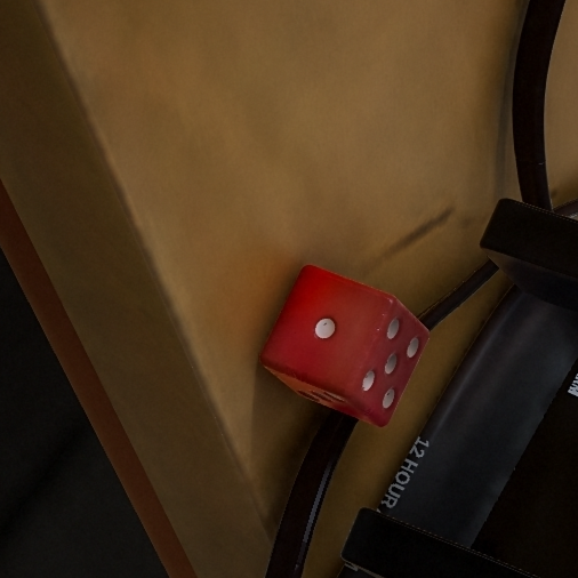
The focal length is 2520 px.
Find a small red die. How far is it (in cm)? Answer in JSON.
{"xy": [346, 356], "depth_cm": 32.9}
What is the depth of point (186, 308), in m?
0.315
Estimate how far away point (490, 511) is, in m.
0.376
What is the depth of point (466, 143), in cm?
36.6
